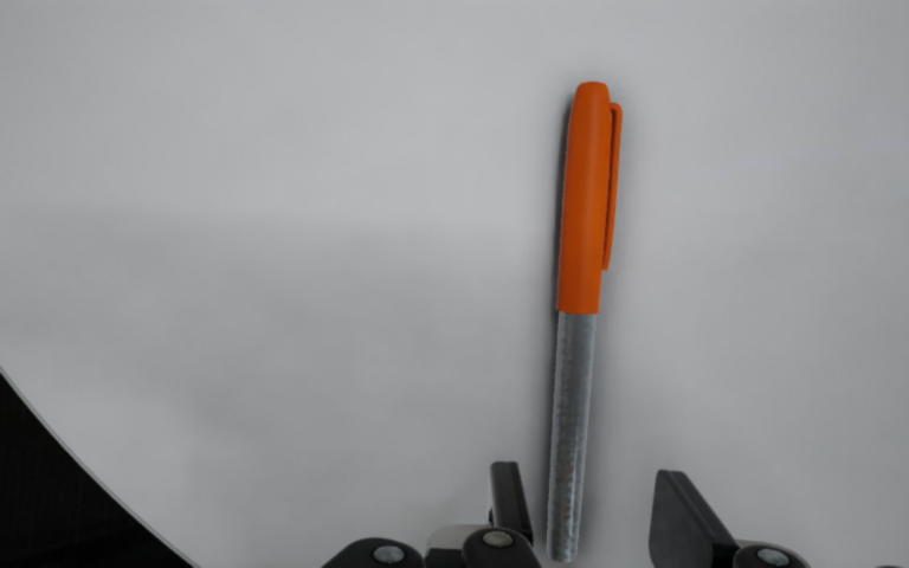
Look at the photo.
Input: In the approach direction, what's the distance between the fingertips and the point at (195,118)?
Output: It's 53 mm.
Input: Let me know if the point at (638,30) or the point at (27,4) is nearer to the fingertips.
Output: The point at (638,30).
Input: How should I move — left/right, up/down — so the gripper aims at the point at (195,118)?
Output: Translate 107 mm left and 94 mm up.
